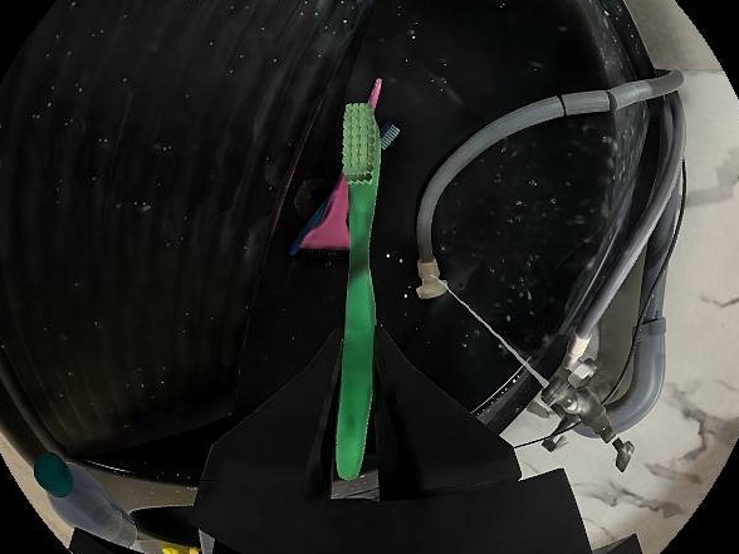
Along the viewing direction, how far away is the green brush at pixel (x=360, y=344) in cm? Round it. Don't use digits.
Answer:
Eleven centimetres.
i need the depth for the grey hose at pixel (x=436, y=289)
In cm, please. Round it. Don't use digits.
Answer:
Thirty-five centimetres.
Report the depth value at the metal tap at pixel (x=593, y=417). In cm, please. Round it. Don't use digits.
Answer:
Sixteen centimetres.
